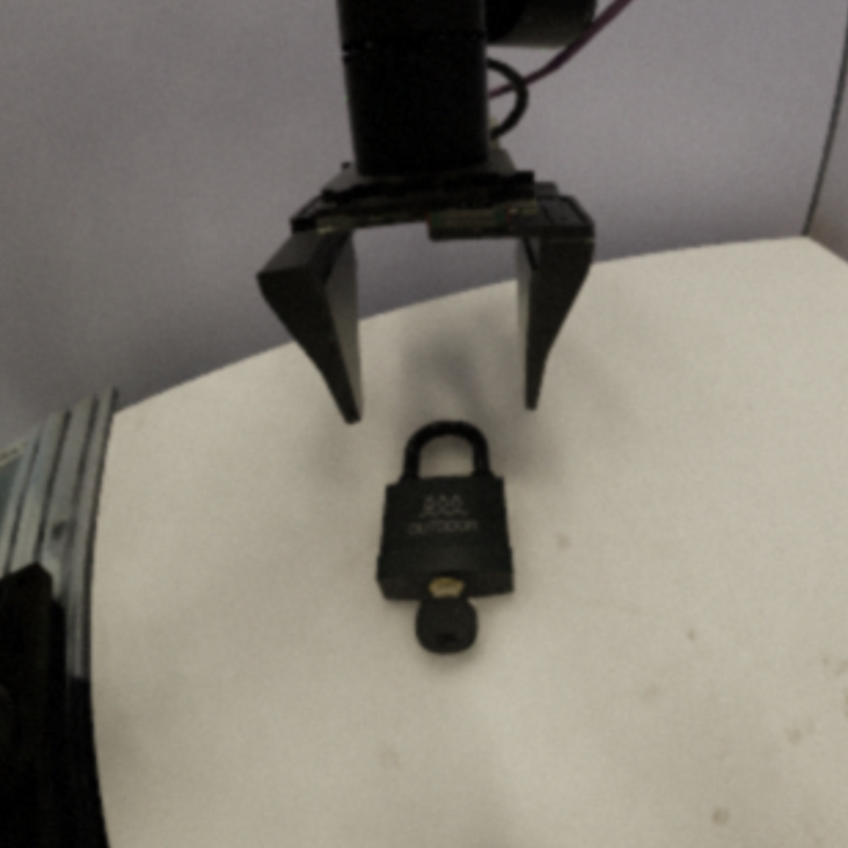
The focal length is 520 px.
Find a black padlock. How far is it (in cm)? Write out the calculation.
Position in the image: (439, 527)
Endpoints: (382, 509), (506, 509)
Size in the image = 506 - 382 = 124 px
Physical size: about 5.4 cm
Depth = focal length * physical size / size in the image = 520 * 5.4 / 124 = 22.6 cm
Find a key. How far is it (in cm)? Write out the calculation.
Position in the image: (458, 612)
Endpoints: (424, 647), (470, 600)
Size in the image = sqrt((470 - 424)^2 + (647 - 600)^2) = 66 px
Physical size: about 2.6 cm
Depth = focal length * physical size / size in the image = 520 * 2.6 / 66 = 20.5 cm
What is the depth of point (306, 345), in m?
0.196
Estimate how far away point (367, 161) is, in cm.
17.0
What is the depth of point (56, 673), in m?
0.190
